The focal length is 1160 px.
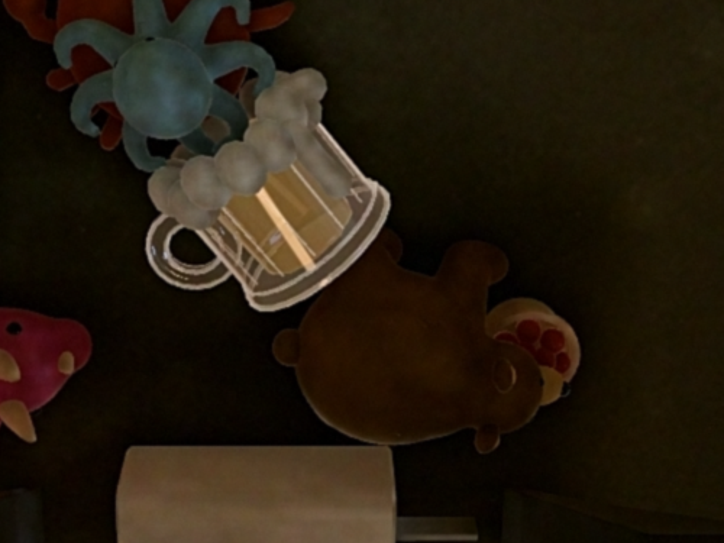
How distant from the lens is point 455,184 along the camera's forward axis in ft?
0.577

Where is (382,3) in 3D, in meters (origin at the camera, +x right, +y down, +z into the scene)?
(0.003, -0.038, 0.163)

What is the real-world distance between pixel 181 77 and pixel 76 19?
0.021 meters

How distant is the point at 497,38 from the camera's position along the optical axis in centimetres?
16.6

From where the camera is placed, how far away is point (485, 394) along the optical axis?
164 millimetres

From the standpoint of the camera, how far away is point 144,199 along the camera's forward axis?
175mm

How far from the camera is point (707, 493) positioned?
20.3cm

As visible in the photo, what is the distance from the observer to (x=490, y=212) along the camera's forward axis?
178mm

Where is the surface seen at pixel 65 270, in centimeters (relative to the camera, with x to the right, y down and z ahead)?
(-4.6, 0.0, 18.0)

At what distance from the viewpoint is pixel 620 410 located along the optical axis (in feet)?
0.639

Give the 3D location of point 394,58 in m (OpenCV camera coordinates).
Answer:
(0.005, -0.031, 0.167)

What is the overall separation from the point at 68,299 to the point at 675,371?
9.9 centimetres

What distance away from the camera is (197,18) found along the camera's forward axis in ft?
0.487

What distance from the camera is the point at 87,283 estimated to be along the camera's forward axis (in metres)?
0.181
